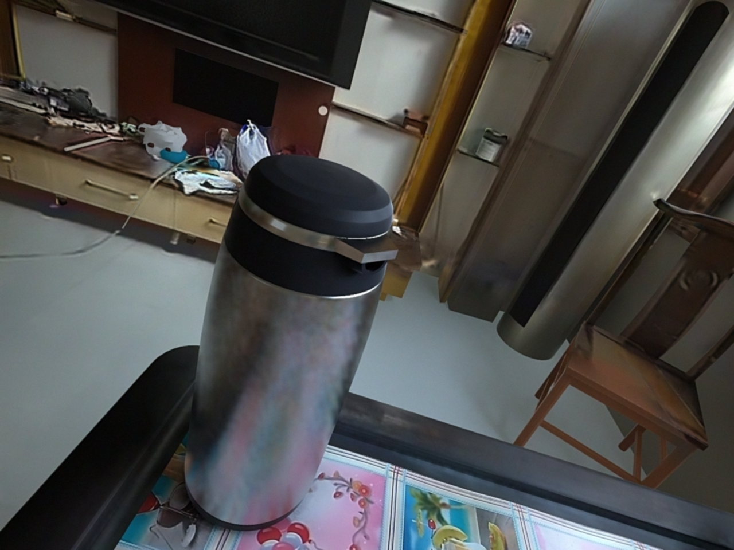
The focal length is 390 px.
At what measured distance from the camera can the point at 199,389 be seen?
0.29 metres

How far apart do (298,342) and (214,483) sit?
0.17m

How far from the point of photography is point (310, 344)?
0.25m

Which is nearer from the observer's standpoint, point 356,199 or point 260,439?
point 356,199

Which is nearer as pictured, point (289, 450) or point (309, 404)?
point (309, 404)

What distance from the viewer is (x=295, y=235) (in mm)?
218

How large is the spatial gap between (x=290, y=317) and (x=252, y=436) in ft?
0.36

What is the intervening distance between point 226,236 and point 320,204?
0.07 meters

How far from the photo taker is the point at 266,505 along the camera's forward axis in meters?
0.33

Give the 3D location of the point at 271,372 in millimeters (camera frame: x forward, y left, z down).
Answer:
(253, 62, 63)

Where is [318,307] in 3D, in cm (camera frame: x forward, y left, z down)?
(23.5, 2.9, 1.9)

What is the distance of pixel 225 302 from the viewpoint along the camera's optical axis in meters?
0.25

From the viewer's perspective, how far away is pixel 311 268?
224 mm

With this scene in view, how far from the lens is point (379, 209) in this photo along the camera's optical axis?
0.776 feet

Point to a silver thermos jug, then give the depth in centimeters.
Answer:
(305, 299), 23.1 centimeters

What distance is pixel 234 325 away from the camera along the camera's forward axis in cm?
24.7

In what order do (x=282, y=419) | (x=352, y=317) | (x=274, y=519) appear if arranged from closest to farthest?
(x=352, y=317), (x=282, y=419), (x=274, y=519)

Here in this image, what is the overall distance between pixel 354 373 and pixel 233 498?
147mm
